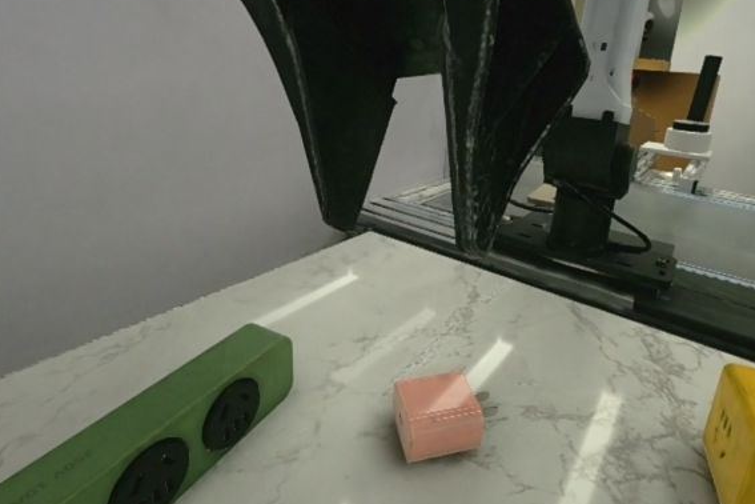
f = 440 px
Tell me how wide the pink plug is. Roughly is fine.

5 centimeters.

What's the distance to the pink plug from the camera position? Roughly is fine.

24 centimeters.

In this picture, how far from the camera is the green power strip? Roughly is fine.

23 centimeters.

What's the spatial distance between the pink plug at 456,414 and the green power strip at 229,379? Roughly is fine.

12 centimeters.

